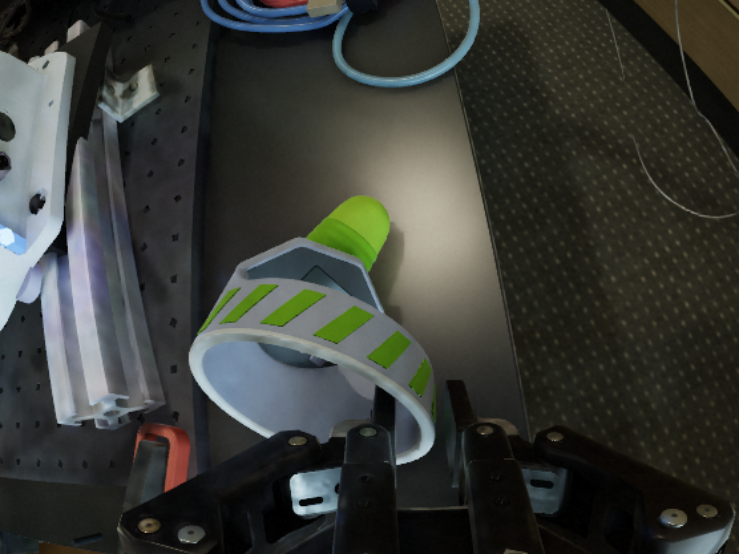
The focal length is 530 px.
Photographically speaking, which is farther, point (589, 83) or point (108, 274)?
point (589, 83)

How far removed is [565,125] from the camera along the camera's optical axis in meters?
1.024

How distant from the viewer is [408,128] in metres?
0.271

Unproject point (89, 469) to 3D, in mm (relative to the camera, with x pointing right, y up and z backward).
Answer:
(-165, -115, -266)

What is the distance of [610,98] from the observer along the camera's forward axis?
1.003 metres

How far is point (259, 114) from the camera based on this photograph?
0.312 m

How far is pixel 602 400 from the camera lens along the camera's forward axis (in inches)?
33.66

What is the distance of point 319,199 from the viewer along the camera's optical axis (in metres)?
0.277

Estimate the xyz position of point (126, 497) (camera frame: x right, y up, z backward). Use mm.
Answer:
(-119, -109, -224)

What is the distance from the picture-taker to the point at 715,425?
76.5 cm

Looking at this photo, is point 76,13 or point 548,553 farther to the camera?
point 76,13

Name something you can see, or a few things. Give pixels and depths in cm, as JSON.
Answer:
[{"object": "white green handheld gadget", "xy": [320, 342], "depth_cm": 14.0}]

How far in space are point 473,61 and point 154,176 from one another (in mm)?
1020

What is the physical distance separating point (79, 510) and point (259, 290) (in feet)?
0.793

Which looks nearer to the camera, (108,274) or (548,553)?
(548,553)

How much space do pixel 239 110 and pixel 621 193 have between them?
2.802 ft

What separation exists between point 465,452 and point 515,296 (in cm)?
87.6

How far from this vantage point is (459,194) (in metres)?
0.250
